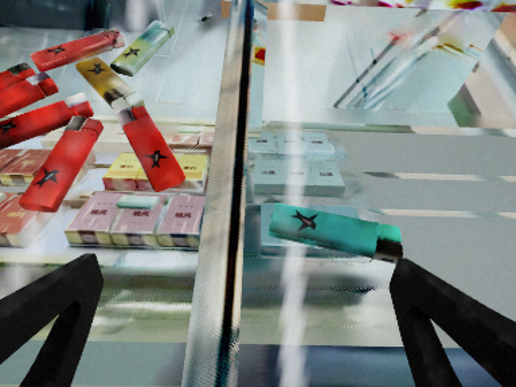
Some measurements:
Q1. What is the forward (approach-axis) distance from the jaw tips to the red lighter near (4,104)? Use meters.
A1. 0.173

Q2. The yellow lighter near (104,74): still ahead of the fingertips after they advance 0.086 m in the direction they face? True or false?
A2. True

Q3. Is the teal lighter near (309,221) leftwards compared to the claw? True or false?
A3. False

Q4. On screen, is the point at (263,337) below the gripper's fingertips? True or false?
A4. True

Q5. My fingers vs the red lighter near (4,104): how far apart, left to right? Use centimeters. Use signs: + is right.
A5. -19.2

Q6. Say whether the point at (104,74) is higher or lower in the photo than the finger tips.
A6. Higher

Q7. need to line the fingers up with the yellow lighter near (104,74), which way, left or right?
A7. left

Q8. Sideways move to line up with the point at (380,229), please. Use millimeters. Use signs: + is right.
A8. 80

